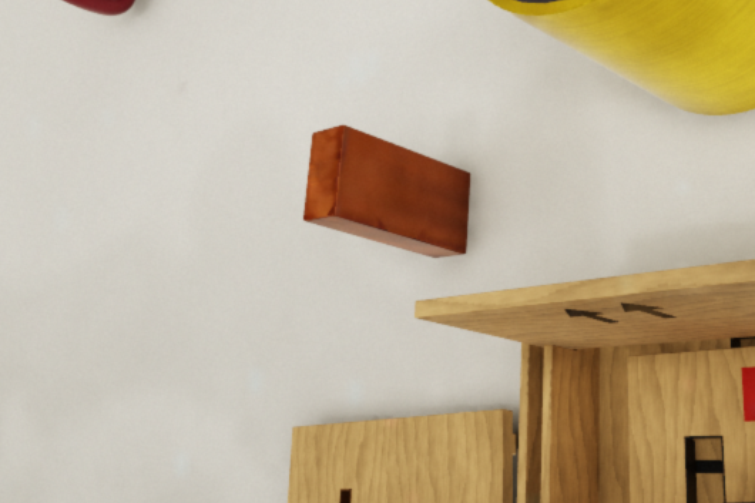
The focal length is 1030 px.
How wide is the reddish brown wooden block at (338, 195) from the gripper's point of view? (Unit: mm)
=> About 31 mm.
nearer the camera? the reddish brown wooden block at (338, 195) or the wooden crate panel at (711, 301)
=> The wooden crate panel.
